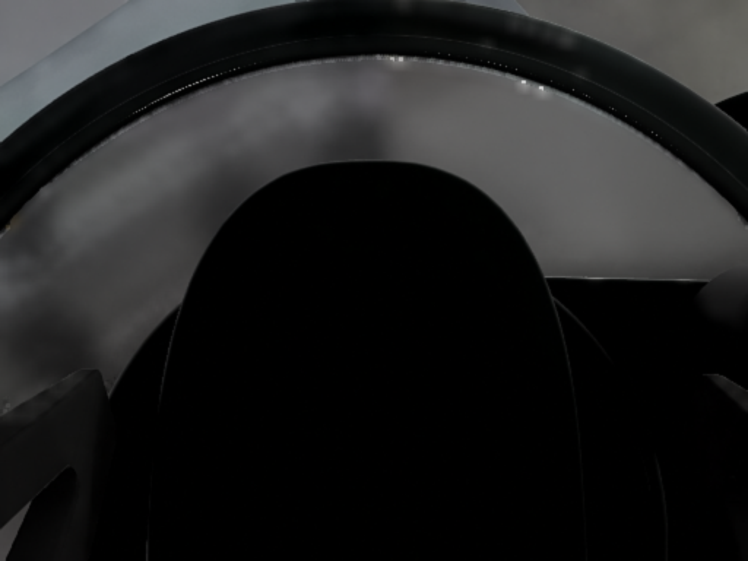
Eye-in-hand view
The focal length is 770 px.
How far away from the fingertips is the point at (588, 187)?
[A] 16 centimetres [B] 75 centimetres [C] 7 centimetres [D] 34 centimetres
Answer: [C] 7 centimetres
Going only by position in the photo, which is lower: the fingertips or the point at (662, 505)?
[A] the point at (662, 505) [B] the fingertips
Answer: [A] the point at (662, 505)
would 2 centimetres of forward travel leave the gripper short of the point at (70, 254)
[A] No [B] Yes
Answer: [B] Yes
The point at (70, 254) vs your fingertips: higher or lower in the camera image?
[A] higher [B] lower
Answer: [A] higher
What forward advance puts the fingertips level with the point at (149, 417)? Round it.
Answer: 1 centimetre
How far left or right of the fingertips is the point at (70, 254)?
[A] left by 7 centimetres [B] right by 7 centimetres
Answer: [A] left by 7 centimetres
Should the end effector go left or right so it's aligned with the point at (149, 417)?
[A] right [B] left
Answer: [B] left
